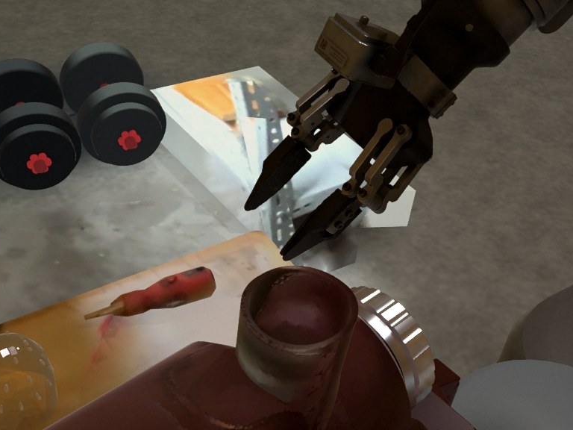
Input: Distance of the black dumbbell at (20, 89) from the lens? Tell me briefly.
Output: 182 cm from the camera.
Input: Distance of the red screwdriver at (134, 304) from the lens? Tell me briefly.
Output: Around 55 cm.
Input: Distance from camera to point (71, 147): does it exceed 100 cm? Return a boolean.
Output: True
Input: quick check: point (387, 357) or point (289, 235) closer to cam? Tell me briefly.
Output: That's point (387, 357).
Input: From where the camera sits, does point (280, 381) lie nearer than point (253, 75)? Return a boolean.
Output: True
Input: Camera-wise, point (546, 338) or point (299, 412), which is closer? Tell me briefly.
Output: Point (299, 412) is closer.
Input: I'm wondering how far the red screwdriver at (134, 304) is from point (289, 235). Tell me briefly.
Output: Best guess: 104 cm.
